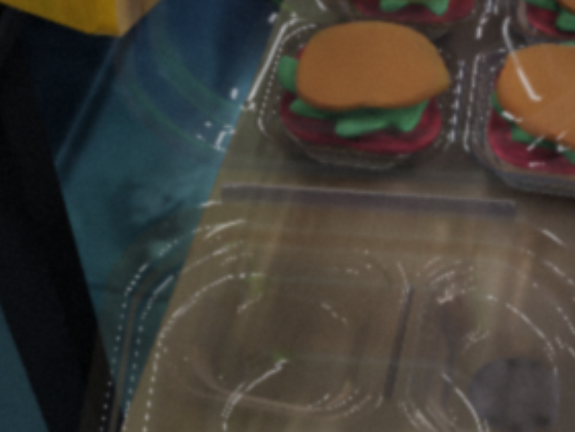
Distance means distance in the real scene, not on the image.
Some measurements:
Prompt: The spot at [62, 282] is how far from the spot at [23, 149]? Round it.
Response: Somewhere around 0.12 meters.

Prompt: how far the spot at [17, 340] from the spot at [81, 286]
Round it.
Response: About 0.06 meters.

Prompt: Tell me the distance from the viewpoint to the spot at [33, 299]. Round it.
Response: Roughly 0.72 meters.

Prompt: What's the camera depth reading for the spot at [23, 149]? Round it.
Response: Looks like 0.62 meters.

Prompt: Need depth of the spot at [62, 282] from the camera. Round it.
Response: It's about 0.72 meters away.

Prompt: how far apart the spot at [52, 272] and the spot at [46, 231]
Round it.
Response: 0.03 meters

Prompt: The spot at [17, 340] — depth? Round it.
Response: Looks like 0.76 meters.

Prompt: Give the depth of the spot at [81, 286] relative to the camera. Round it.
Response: The depth is 0.75 meters.

